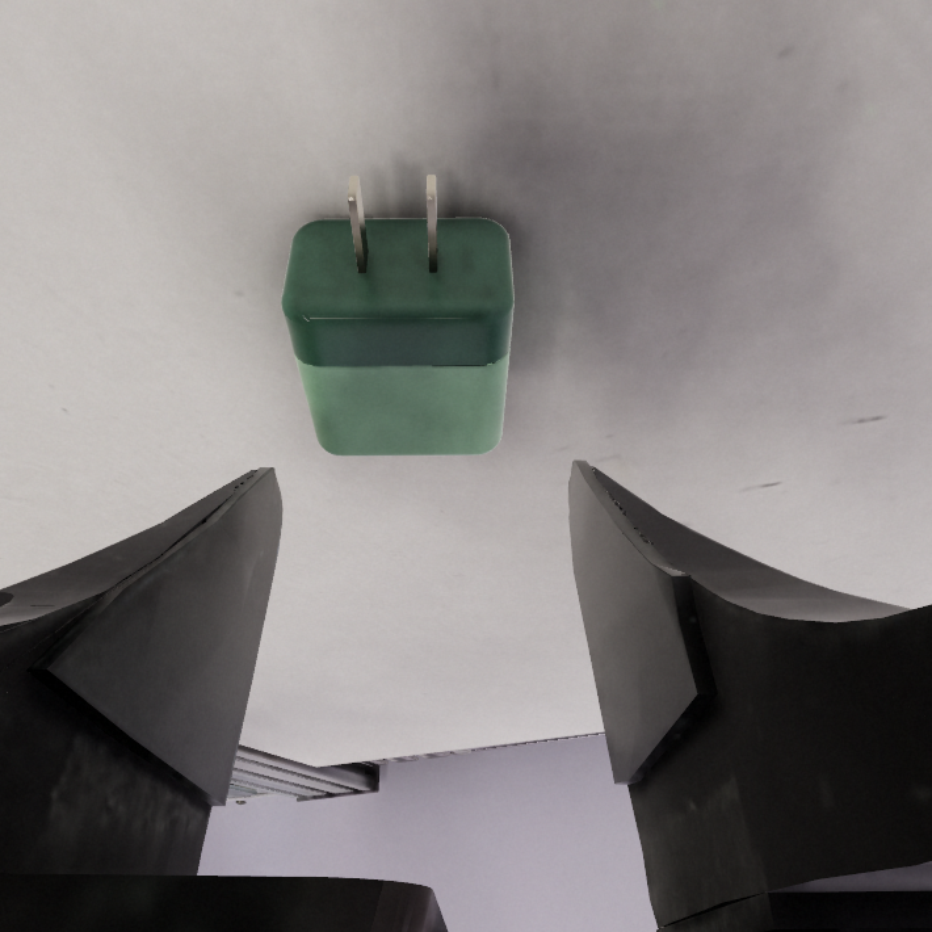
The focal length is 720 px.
Are my fingertips within 100 mm of the surface at [569, 419]?
yes

right of the claw: the surface at [66, 64]?
no

Tell me the sideways offset of the green charger plug at [435, 380] relative to the end effector. (in mm)
right by 3 mm

Find the depth of the green charger plug at [435, 380]. (in mm)
~137 mm

What's the approach-axis offset to the surface at [66, 64] from the fingertips? (in mm)
~35 mm

